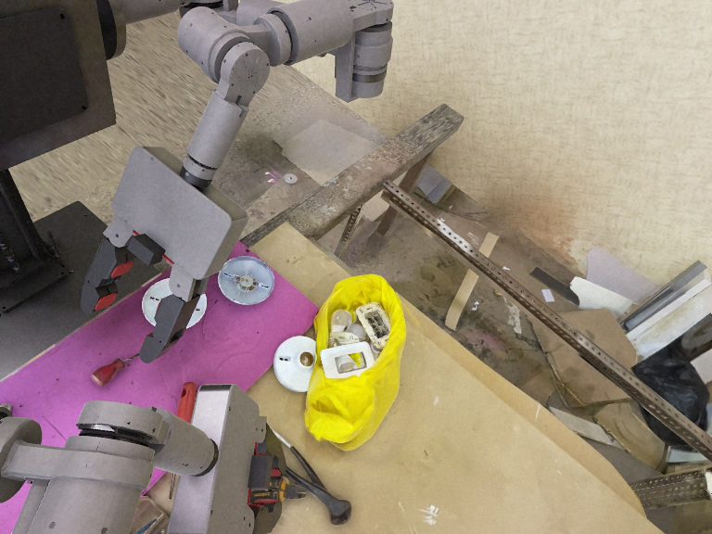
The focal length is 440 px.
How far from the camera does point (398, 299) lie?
944mm

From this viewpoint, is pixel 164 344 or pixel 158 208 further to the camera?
pixel 164 344

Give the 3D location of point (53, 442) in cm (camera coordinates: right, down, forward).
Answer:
(-47.9, 27.8, 69.7)

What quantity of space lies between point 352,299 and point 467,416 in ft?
1.165

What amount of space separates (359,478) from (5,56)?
81.8 cm

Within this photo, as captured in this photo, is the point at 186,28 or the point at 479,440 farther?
the point at 479,440

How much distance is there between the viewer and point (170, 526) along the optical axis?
0.467 metres

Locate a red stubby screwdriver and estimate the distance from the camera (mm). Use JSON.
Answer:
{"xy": [101, 376], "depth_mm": 745}

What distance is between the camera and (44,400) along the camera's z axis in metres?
0.726

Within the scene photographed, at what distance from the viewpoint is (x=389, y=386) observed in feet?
2.748

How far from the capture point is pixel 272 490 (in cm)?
74.9

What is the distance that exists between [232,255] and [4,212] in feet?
1.705

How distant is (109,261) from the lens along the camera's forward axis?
2.178ft

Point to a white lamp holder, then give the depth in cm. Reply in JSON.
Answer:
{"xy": [299, 377], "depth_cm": 86.8}

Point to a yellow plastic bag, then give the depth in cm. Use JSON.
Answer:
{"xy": [338, 403], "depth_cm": 75.5}

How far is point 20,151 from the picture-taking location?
23.59 inches

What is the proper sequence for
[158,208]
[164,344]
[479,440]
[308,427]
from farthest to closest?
[479,440], [308,427], [164,344], [158,208]

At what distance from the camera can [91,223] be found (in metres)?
1.286

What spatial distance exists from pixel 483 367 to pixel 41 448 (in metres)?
0.902

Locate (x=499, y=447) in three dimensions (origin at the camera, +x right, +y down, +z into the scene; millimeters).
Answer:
(305, 384, 937)
